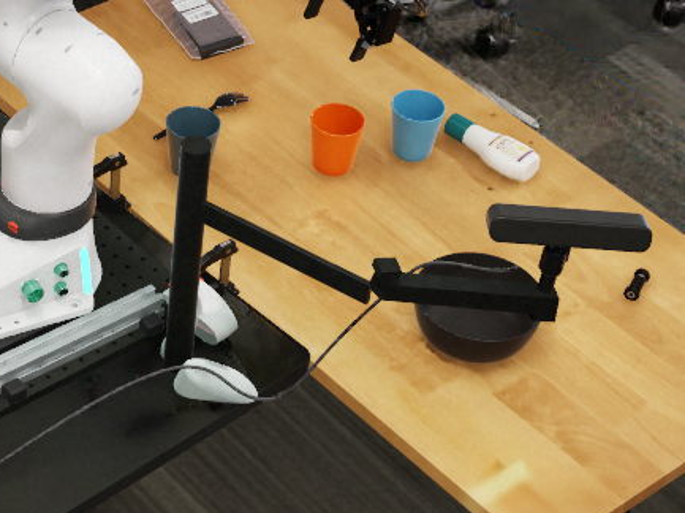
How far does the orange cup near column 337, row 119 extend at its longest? about 10 centimetres
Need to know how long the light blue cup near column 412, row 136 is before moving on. about 10 centimetres
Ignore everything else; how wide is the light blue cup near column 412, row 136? about 7 centimetres
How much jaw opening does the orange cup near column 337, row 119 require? about 7 centimetres
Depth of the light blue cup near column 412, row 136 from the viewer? about 289 centimetres
